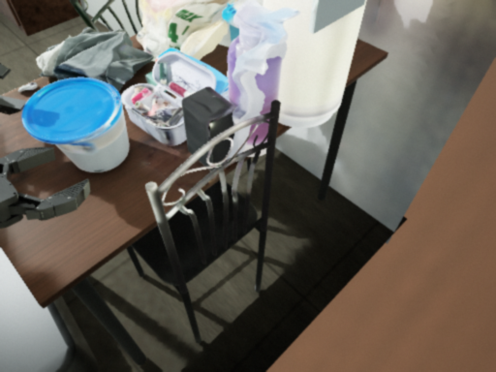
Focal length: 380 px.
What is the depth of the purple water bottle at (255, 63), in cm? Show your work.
Physical span ≈ 10.4 cm
Opposite edges: (227, 57), (280, 70)
Span in the image = sqrt((280 - 227)^2 + (70 - 57)^2) = 55 px
Distance = focal length * physical span / span in the image = 380 * 10.4 / 55 = 71.9 cm
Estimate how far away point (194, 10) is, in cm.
107.6
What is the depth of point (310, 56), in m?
0.803
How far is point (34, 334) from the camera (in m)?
1.067
